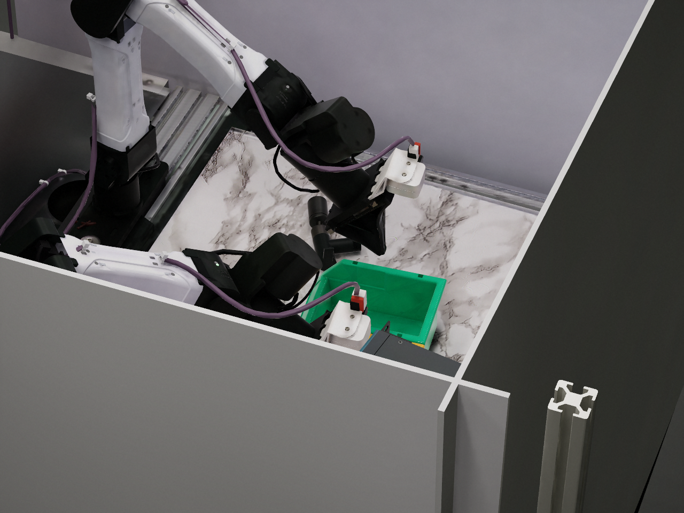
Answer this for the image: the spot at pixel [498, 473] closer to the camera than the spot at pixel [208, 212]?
Yes.
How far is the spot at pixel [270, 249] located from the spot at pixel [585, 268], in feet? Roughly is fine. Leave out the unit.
2
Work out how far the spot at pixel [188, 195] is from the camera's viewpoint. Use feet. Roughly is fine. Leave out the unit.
10
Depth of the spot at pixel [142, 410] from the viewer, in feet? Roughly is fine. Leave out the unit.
6
